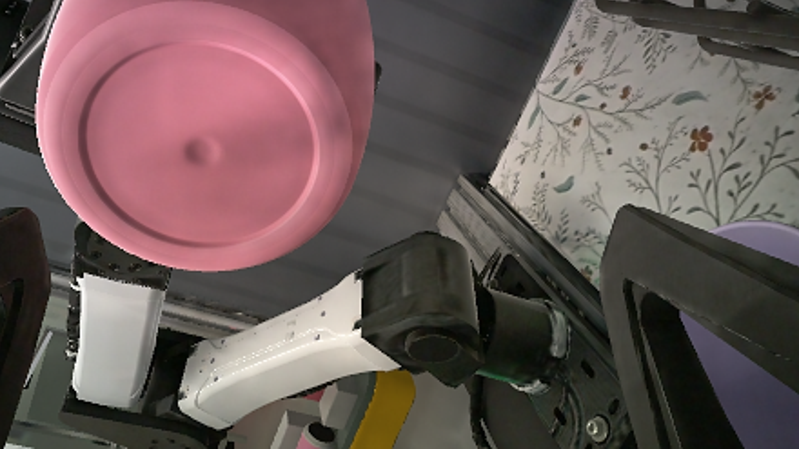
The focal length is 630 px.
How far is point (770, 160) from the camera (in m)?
0.364
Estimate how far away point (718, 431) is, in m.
0.084
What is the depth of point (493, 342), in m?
0.432
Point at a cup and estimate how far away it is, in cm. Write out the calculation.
Position in the image: (260, 133)
Edge pixels: (36, 98), (374, 98)
Size in the image = 374 − 36 = 338 px
Actual size ≈ 5.9 cm
Distance = focal length × actual size ÷ size in the image = 630 × 5.9 ÷ 338 = 11.0 cm
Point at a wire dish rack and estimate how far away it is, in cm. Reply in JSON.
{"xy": [781, 28], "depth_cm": 19.3}
